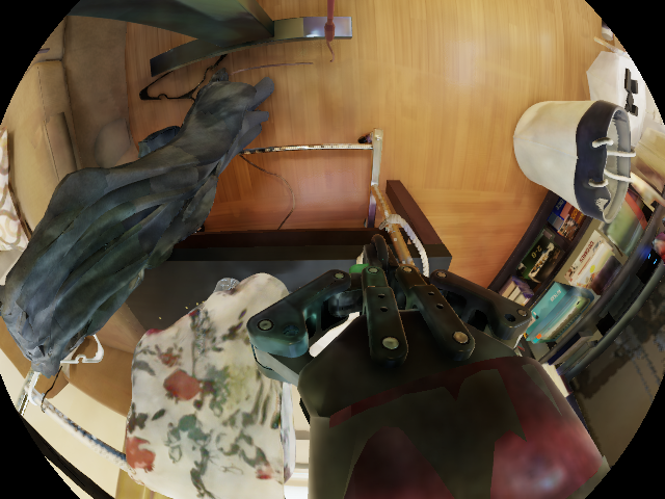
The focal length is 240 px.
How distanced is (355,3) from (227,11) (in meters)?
0.488

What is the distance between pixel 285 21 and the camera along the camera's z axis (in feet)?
1.404

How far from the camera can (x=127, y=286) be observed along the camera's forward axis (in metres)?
0.390

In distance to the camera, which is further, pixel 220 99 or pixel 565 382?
pixel 565 382

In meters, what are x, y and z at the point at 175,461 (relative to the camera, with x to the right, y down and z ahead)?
(-0.158, 0.212, 0.142)

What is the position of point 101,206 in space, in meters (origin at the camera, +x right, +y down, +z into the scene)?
(-0.275, -0.051, 0.195)

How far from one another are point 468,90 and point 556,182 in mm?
455

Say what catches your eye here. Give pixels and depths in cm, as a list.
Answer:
- fabric basket (566, 159): 48.1 cm
- white rope (394, 217): 40.3 cm
- hanger (187, 96): 61.9 cm
- dark grey garment (73, 281): 16.6 cm
- clothes rack (367, 137): 68.4 cm

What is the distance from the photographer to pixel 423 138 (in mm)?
744

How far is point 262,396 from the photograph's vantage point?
211 millimetres

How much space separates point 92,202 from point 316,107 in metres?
0.683

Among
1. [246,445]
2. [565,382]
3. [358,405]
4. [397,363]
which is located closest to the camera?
[358,405]

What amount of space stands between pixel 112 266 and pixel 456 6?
3.709 feet

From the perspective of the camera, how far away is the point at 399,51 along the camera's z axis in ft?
1.869

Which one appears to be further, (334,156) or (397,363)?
(334,156)

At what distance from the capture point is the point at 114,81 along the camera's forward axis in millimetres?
469

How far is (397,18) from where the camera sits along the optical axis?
49.9 cm

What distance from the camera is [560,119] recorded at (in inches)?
17.64
